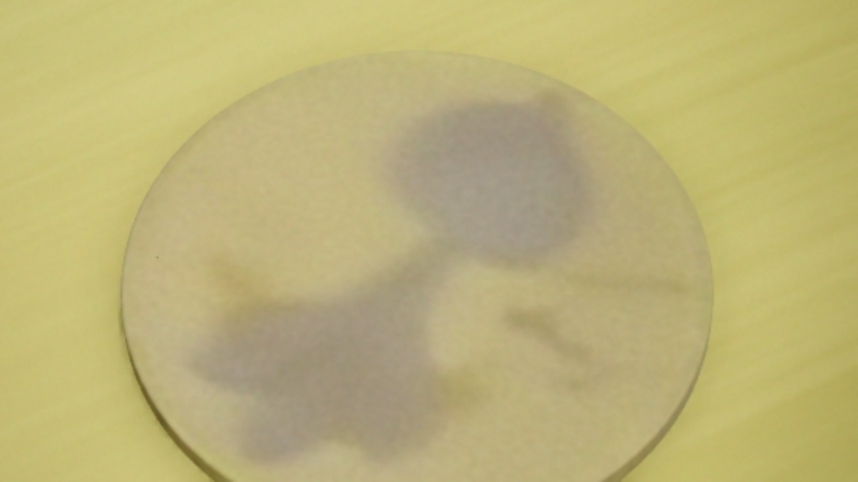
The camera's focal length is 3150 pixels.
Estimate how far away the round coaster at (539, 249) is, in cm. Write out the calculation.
Actual size ~ 8.9 cm
Edge pixels: (122, 266), (712, 266)
Size in the image = 712 - 122 = 590 px
Depth = focal length * actual size / size in the image = 3150 * 8.9 / 590 = 47.5 cm
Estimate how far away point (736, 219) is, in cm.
48.5
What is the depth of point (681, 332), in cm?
46.7
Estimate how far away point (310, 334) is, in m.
0.468
